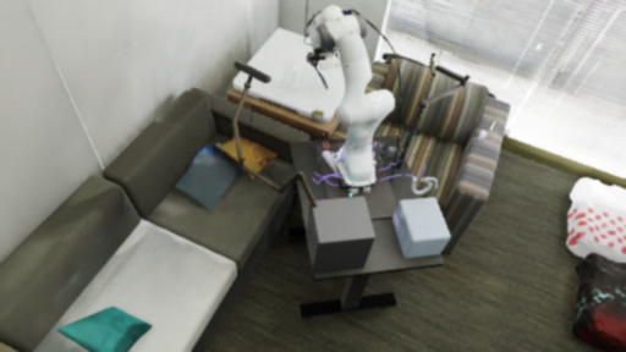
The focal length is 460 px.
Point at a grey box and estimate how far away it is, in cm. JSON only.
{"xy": [349, 219], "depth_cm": 169.6}
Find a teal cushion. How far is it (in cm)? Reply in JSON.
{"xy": [122, 326], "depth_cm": 181.2}
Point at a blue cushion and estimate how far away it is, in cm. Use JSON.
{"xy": [209, 168], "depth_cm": 237.7}
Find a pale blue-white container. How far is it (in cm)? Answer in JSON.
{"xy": [417, 223], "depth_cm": 183.2}
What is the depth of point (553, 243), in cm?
288.9
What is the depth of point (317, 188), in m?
2.08
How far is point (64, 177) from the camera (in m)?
1.92
